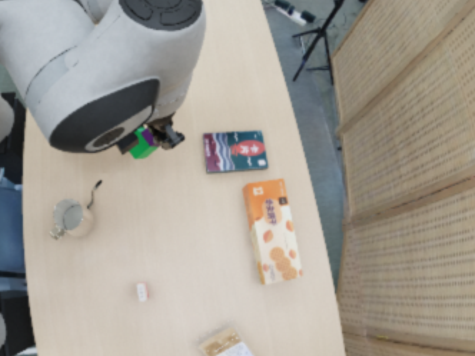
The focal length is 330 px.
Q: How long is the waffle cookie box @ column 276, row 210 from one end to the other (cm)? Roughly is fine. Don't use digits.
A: Twenty-two centimetres.
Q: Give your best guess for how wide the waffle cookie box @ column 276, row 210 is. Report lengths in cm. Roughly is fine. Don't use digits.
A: Nine centimetres.
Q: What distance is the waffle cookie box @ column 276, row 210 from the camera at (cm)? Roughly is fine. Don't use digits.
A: Seventy-one centimetres.
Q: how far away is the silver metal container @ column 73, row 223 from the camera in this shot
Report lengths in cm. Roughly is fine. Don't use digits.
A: Sixty-six centimetres.
